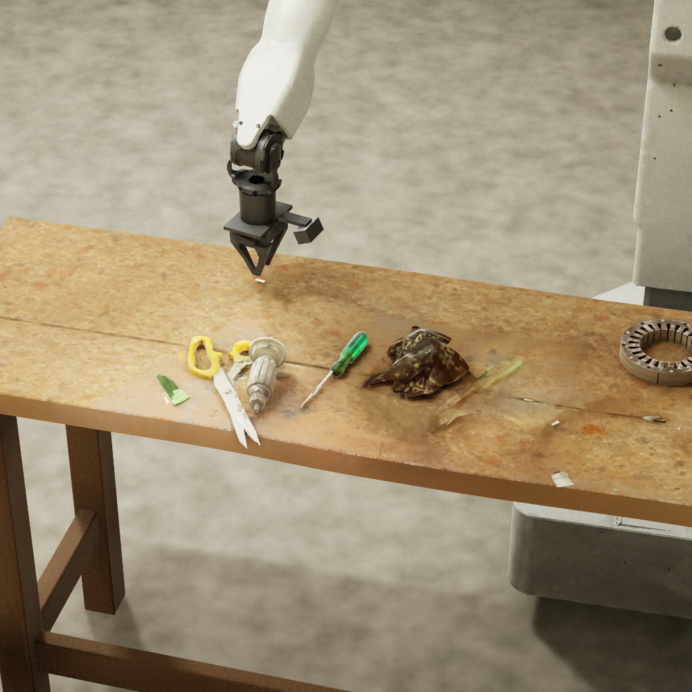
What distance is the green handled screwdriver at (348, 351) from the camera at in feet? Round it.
10 feet
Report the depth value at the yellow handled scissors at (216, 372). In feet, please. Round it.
9 feet
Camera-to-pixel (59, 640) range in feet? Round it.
11 feet
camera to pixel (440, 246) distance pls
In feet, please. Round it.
15 feet
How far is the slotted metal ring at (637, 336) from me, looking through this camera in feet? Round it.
10 feet
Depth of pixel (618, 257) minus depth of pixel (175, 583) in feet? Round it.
3 feet
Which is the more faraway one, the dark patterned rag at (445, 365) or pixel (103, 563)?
Pixel (103, 563)
